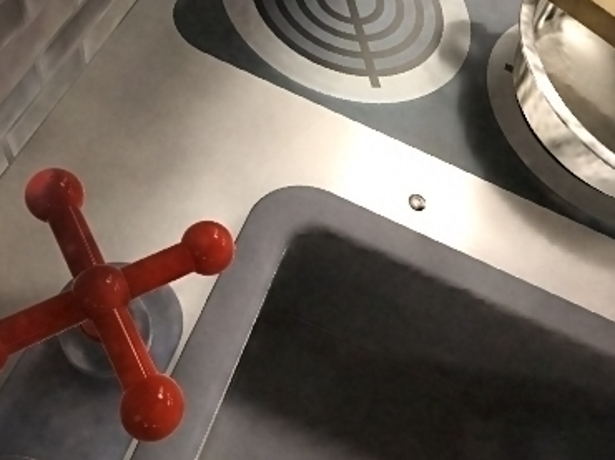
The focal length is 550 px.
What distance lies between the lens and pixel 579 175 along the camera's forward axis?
0.761 feet

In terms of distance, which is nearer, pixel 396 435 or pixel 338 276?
pixel 338 276

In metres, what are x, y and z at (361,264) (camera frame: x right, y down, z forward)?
(0.019, 0.013, 0.202)

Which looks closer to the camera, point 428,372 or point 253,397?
point 253,397

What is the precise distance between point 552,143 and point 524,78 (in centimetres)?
2.9

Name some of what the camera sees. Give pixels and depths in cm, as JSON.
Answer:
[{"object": "red cross tap handle", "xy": [98, 318], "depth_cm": 10.5}]

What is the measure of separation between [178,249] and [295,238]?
81mm

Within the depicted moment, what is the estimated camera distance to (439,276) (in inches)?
7.80

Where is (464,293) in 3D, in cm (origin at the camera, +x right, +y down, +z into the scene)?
(5.4, 2.2, 19.9)

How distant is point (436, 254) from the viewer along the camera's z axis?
0.660 feet

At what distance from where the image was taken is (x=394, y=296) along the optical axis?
8.35 inches

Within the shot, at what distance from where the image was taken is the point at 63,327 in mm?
104

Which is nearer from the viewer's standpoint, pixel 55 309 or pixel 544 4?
pixel 55 309

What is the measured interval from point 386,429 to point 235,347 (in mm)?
106

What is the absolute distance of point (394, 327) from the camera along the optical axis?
231 millimetres

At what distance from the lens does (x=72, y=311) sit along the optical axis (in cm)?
10.4

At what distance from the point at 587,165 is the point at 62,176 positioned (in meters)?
0.195

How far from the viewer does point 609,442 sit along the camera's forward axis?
0.234 meters
